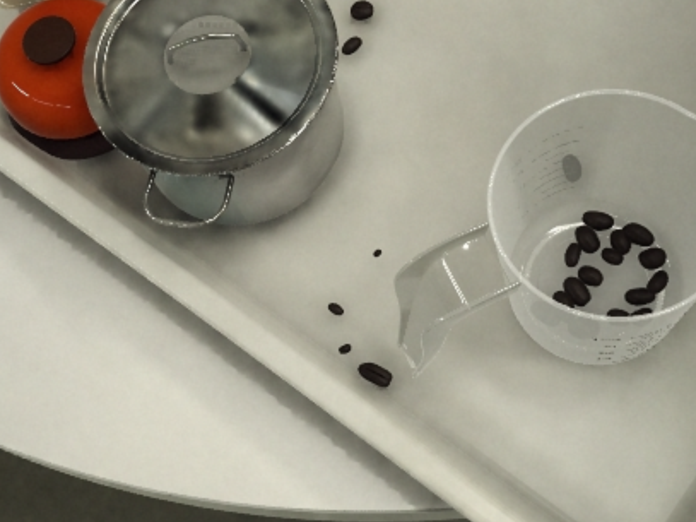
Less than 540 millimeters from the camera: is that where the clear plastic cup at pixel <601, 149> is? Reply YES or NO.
YES
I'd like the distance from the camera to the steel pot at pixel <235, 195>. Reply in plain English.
The image puts the steel pot at pixel <235, 195> at a depth of 439 millimeters.
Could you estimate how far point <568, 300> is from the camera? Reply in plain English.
The image puts point <568, 300> at a depth of 437 millimeters.
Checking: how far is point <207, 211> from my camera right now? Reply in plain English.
The distance from the camera to point <207, 211> is 457 millimeters.
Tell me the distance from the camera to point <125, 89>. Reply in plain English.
In camera coordinates, point <125, 89> has a depth of 426 millimeters.
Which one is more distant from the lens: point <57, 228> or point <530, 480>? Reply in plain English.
Between point <57, 228> and point <530, 480>, the greater distance from the camera belongs to point <57, 228>.
